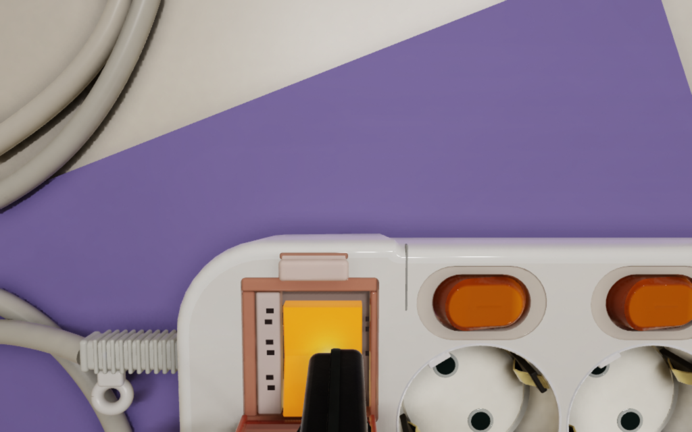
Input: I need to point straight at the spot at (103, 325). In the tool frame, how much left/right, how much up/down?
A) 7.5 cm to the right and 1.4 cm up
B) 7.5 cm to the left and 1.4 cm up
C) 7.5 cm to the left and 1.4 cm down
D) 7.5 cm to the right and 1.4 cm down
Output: C
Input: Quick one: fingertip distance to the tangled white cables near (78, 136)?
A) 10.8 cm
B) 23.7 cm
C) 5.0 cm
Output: A
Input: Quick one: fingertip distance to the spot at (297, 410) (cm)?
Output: 2.1 cm
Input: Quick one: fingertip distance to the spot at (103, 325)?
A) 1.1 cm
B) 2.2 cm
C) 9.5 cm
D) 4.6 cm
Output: C
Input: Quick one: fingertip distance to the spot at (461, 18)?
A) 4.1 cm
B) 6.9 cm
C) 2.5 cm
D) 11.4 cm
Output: D
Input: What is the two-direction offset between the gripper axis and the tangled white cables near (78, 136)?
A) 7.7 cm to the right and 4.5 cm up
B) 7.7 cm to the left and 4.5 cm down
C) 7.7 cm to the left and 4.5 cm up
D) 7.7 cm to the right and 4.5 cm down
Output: C
